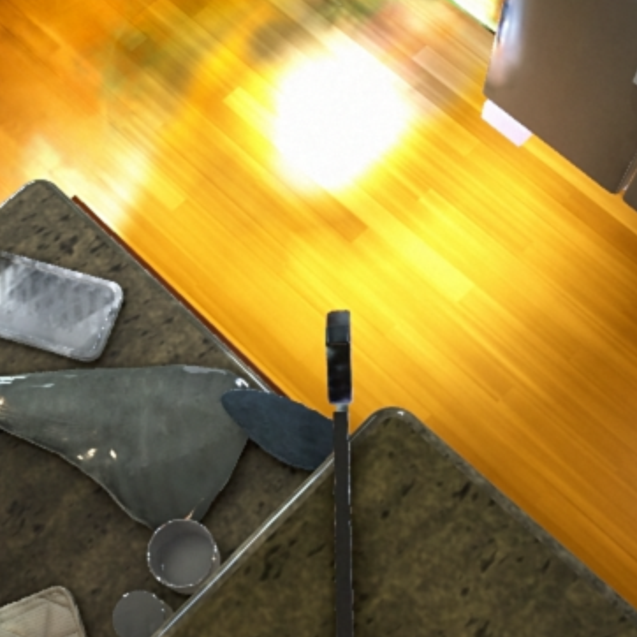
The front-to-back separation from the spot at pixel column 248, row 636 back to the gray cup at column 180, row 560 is 7.6 in.
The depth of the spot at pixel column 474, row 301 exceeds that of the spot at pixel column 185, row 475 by 43.5 in.
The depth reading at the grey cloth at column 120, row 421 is 41.5 in.
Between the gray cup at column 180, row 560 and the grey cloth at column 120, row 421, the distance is 6.5 in.
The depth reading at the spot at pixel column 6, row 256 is 45.4 in.
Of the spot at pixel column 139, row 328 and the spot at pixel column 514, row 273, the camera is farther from the spot at pixel column 514, row 273.
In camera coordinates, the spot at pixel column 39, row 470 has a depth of 41.7 in.
